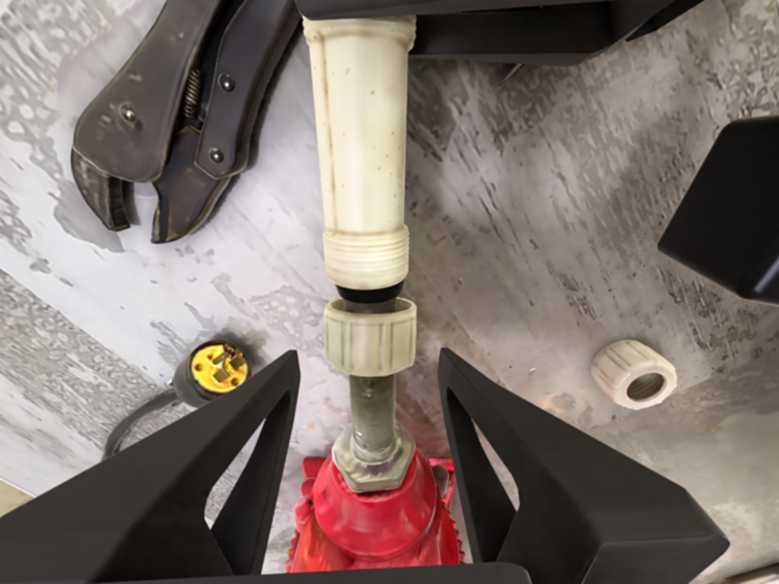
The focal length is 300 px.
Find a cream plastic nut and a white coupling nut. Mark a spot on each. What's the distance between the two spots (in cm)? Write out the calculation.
Cream plastic nut: pixel (618, 375), depth ≈ 18.5 cm
White coupling nut: pixel (365, 353), depth ≈ 11.1 cm
Difference in the image plane ≈ 15.2 cm
Depth difference = 18.5 − 11.1 = 7.4 cm
Straight-line distance = √(difference in the image plane² + depth difference²) = √(15.2² + 7.4²) = 16.9 cm
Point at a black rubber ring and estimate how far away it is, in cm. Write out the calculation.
Location: (367, 296)
Edge pixels: (339, 295), (403, 288)
Span in the image = √((403 − 339)² + (295 − 288)²) = 64 px
Real span ≈ 2.4 cm
Distance = focal length × real span ÷ span in the image = 300 × 2.4 ÷ 64 = 11.2 cm
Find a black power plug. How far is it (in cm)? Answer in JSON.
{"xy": [205, 378], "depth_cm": 17.3}
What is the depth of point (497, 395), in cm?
7.5
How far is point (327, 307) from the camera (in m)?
0.12
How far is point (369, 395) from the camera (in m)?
0.12
